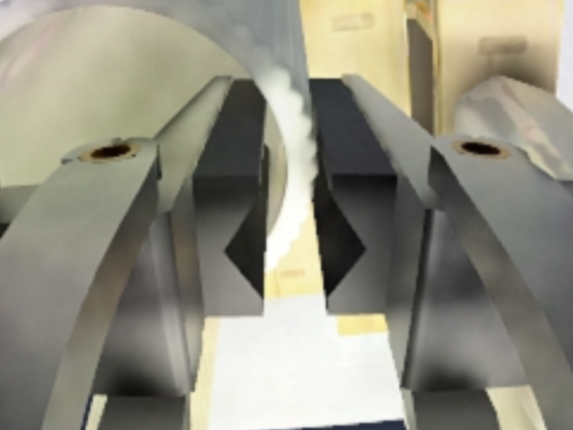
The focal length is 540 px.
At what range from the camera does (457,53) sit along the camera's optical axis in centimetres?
25.1

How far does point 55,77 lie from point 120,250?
0.13 m

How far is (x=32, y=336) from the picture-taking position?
0.078 feet

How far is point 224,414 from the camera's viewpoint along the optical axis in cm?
74.6

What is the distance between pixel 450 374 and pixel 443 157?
0.080ft

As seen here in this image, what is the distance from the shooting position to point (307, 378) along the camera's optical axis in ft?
2.26

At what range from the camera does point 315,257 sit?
0.49m

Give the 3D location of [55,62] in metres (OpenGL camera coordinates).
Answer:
(-0.065, 0.045, -0.142)

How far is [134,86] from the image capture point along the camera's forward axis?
191 millimetres

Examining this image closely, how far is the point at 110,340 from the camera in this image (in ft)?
0.17

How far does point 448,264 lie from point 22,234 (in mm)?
37

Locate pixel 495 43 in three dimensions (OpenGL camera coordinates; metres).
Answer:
(0.103, 0.087, -0.247)

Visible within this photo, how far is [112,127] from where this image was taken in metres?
0.17

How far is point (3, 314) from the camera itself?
2.5 cm

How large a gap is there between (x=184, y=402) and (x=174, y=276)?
0.02 m

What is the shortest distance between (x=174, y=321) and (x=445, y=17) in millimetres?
232

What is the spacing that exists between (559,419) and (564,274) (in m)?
0.01

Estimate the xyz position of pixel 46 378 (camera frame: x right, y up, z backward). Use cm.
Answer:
(-1.0, -0.7, -2.1)
